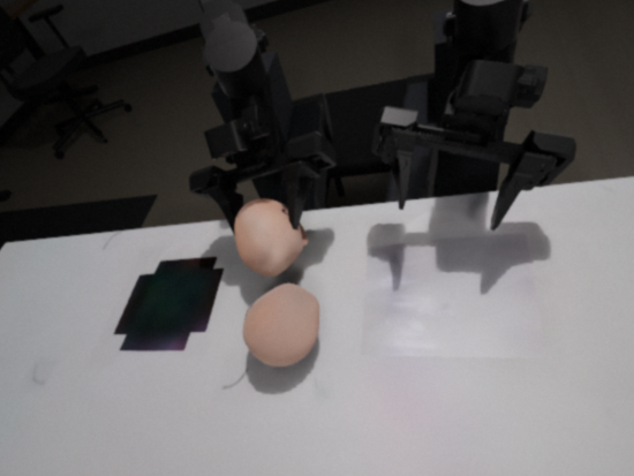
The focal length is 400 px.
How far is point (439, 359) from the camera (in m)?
0.406
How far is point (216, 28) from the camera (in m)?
0.421
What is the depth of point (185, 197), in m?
2.039
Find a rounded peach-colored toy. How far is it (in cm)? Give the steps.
Pixel: (270, 239)
Opposite edges: (242, 207), (291, 265)
Apparent span = sqrt((291 - 242)^2 + (265 - 207)^2) = 76 px
Actual span ≈ 9.2 cm
Distance from the camera = focal length * actual span / apparent span = 400 * 9.2 / 76 = 48.4 cm
